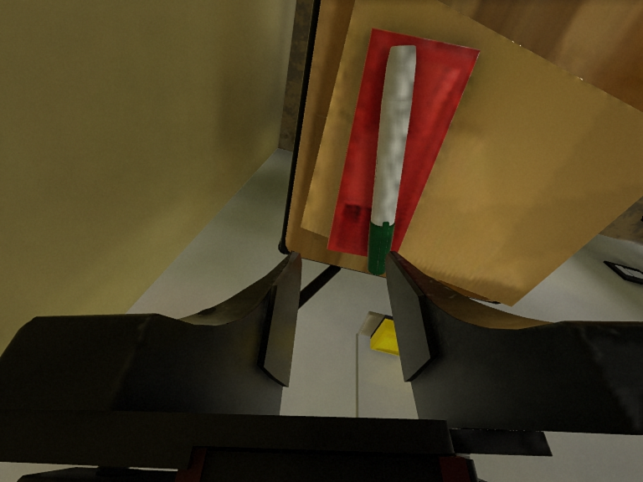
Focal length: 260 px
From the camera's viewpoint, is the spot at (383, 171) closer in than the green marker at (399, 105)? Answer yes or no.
No
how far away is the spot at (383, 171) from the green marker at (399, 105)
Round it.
About 4 centimetres
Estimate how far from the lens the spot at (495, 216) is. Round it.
About 20 centimetres
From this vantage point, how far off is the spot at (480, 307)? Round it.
About 7 centimetres
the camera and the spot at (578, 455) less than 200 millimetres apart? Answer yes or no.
No
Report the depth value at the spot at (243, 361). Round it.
About 7 centimetres
